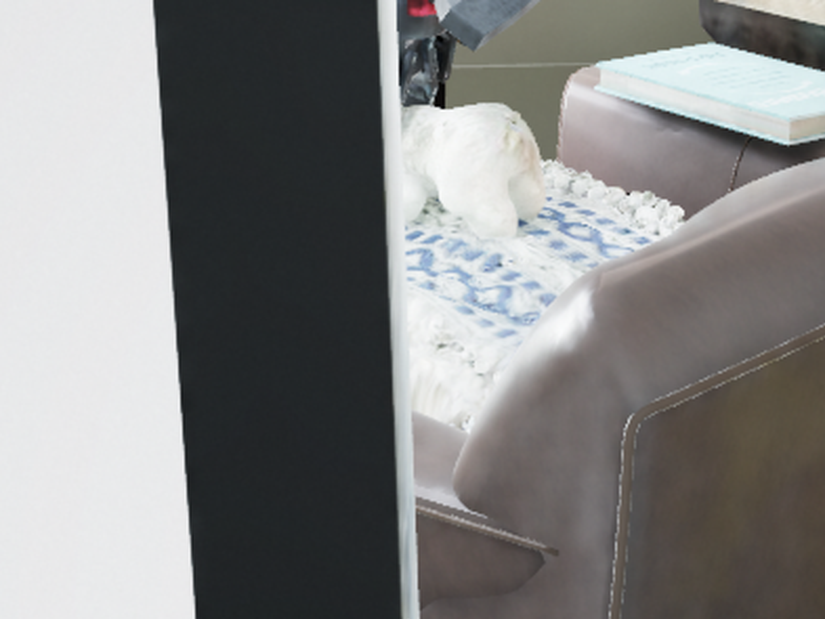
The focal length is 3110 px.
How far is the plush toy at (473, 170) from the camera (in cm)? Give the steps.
Physical size ~ 10.1 cm
Endpoints: (473, 104), (473, 230)
Size in pixels = 230 - 104 = 126 px
Distance = focal length * physical size / size in pixels = 3110 * 10.1 / 126 = 249.3 cm
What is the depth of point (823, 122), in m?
2.724
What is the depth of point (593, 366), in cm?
181.4
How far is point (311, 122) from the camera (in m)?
1.675
